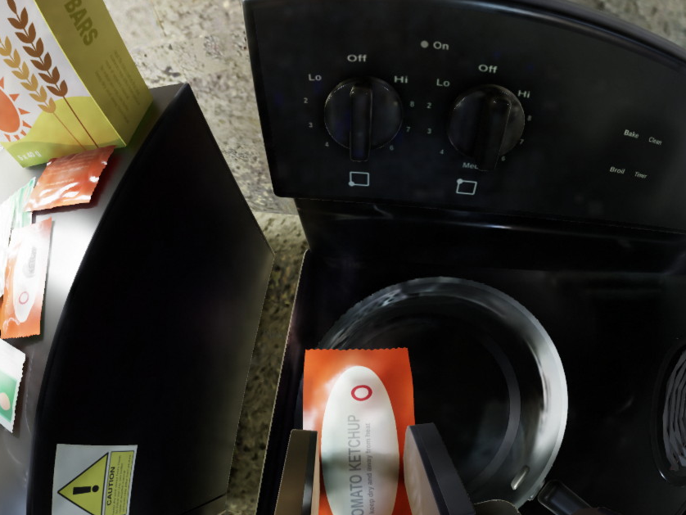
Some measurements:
the sachet at 75,173 left/right of gripper	left
Image-frame vertical shift to point the gripper at the sachet at 75,173	up
the stove knob at 366,127 from gripper fingertips (metres)	0.14
